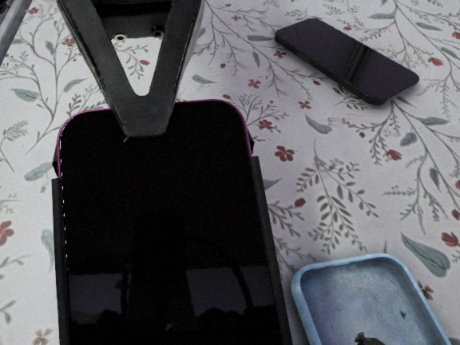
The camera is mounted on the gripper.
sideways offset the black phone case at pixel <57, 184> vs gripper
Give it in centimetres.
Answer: Estimate: 4.3 cm left.
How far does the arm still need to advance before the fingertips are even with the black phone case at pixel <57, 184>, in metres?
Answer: It's 0.040 m.
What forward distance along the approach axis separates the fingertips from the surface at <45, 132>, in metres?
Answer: I'd say 0.215 m.
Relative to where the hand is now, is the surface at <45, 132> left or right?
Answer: Hmm, left.
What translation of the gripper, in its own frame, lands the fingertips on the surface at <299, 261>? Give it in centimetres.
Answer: Move the gripper 8.1 cm right, 5.4 cm down and 11.1 cm forward.
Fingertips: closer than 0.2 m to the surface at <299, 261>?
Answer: Yes.
